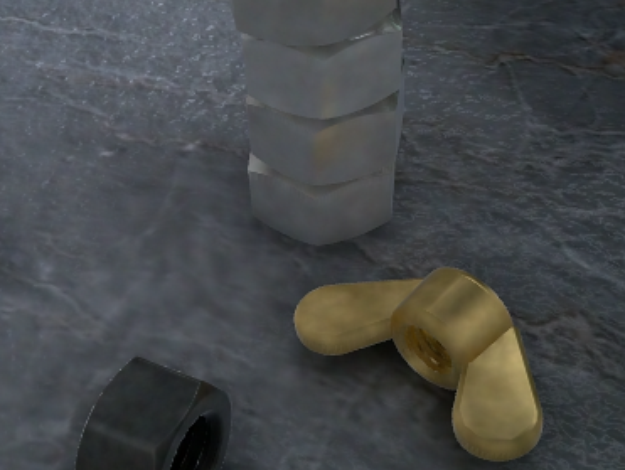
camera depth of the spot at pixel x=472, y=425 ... 15.2 cm
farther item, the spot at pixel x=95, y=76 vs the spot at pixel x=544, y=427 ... the spot at pixel x=95, y=76
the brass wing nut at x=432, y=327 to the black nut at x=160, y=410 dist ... 4.0 cm
